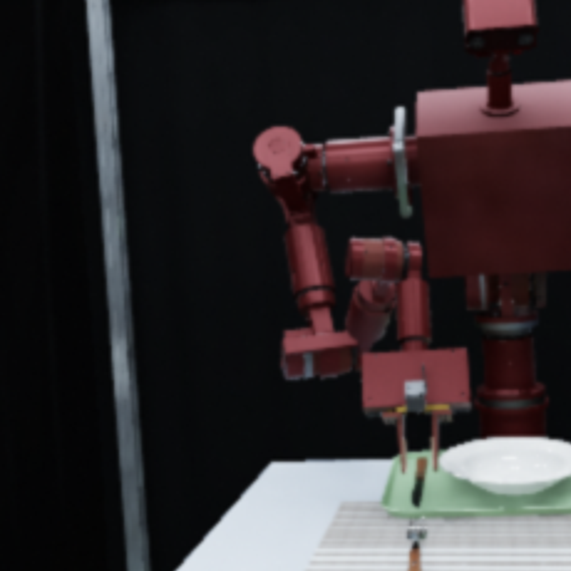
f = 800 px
The segment joining the white deep plate at pixel (497, 465) and the spot at pixel (405, 341) has a length of 0.27 m.
The range from the camera to the white deep plate at pixel (497, 465) is 1.21 m.
The distance between the lens and the spot at pixel (405, 341) is 1.10 m.
From the viewpoint of this photo, the spot at pixel (460, 189) is 1.34 m away.
The spot at pixel (517, 371) appears at a camera distance of 1.51 m.
The image puts the spot at pixel (520, 448) at a depth of 1.22 m.
In camera coordinates, the spot at pixel (455, 137) has a depth of 1.27 m.
Between the spot at pixel (463, 366) and the spot at pixel (351, 175), the one that comes first in depth is the spot at pixel (463, 366).
